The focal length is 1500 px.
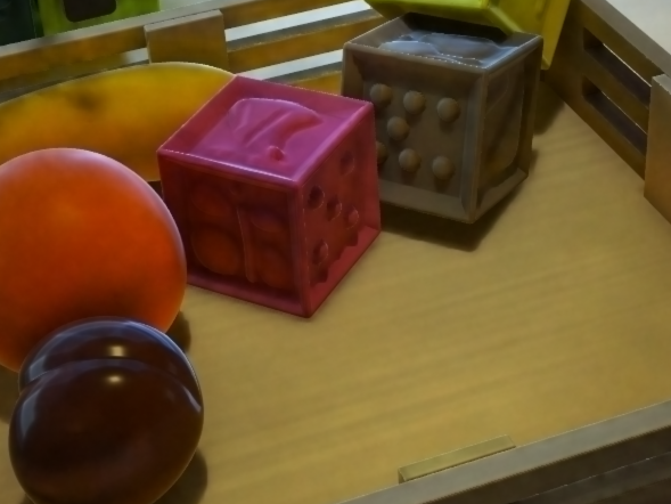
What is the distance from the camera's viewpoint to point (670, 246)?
0.514 m

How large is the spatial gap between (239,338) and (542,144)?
0.154 metres

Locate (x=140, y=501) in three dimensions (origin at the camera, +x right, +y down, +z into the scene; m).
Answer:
(-0.053, 0.068, 0.410)

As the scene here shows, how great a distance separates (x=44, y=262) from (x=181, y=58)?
0.161 meters

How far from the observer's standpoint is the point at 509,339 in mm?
480

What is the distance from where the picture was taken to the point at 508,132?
52.7cm

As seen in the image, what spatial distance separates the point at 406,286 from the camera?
505mm

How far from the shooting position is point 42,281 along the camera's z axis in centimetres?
43.3

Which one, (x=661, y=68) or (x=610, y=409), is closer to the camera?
(x=610, y=409)

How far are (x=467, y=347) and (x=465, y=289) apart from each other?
3.0cm

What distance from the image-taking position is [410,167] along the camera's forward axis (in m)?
0.515

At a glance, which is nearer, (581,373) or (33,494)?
(33,494)

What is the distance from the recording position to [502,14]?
0.533 meters

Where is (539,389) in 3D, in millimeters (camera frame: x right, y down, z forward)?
(63, 42, 459)

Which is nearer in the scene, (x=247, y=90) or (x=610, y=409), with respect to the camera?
(x=610, y=409)

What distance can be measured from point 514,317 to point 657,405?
0.114 m

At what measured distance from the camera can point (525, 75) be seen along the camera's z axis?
1.753ft
